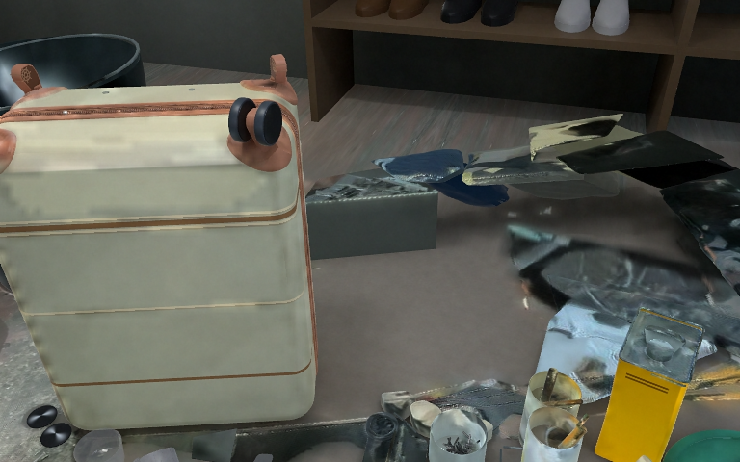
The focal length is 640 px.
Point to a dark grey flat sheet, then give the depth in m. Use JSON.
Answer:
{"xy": [217, 452], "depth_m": 0.983}

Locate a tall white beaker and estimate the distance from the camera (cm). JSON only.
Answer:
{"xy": [550, 435], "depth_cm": 88.9}

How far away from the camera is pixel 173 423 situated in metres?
1.00

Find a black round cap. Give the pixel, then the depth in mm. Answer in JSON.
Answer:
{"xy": [63, 431], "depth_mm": 1018}

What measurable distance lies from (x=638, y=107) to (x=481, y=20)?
0.63 meters

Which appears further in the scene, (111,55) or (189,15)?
(189,15)

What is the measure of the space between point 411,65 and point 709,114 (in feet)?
3.12

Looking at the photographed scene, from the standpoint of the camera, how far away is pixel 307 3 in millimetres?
1813

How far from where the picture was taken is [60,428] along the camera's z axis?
102.3 cm

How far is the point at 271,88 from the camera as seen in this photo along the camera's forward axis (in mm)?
878

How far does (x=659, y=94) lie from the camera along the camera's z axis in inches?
68.67

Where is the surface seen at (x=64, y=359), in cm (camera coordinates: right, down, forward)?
(-44.0, 18.5, 91.6)

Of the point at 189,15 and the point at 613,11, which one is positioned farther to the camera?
the point at 189,15

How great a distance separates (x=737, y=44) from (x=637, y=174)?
499 millimetres

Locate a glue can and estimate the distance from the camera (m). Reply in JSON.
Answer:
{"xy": [644, 372], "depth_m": 0.848}

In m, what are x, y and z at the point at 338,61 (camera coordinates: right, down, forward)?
(-0.103, -0.559, 2.096)

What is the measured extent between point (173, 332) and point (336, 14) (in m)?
1.25

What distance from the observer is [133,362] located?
926 mm

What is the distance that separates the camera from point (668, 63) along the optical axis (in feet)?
5.50

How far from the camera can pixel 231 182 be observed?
77.1 cm
